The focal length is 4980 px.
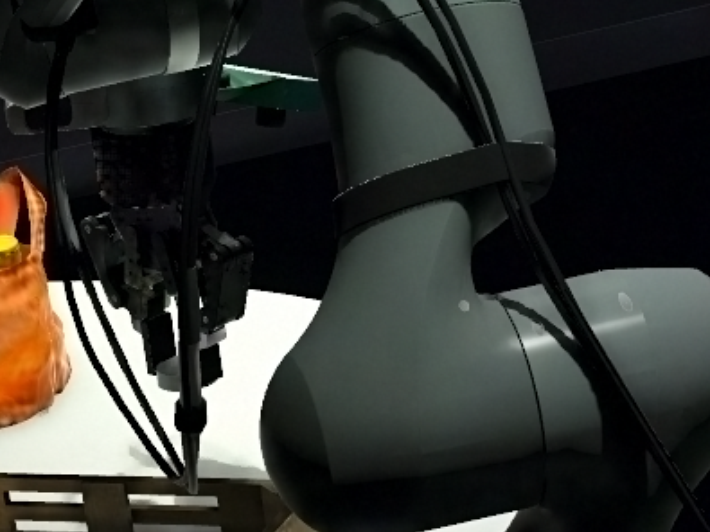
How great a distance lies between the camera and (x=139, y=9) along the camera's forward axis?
9.728ft

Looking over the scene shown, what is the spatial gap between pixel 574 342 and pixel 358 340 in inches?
4.22

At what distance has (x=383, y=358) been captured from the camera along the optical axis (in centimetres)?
245.4

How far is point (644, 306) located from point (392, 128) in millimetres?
154

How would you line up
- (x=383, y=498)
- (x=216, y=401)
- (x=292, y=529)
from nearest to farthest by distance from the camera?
(x=383, y=498) < (x=292, y=529) < (x=216, y=401)

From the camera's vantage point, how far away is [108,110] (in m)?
3.09

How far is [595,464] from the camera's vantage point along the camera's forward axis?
2.48m

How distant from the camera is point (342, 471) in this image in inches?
96.33

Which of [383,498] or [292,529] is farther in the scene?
[292,529]

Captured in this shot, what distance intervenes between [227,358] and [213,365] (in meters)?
0.30

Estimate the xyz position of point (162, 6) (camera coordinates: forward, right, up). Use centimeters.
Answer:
(296.9, -11.5, 15.5)

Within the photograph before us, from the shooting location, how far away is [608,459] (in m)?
2.48

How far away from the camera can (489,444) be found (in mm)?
2456

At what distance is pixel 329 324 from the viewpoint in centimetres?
247.6

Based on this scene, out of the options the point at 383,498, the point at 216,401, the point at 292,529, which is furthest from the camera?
the point at 216,401

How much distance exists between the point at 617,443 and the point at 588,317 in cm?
6.4

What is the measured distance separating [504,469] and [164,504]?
784mm

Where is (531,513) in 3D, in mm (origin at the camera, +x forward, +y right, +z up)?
(2553, 90, -127)

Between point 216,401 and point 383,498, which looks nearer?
point 383,498

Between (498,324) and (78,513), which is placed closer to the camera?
(498,324)

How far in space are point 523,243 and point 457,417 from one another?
9.3cm

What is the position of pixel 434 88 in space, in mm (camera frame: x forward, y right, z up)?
(2482, 39, 88)

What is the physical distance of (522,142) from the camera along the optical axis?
8.153 feet
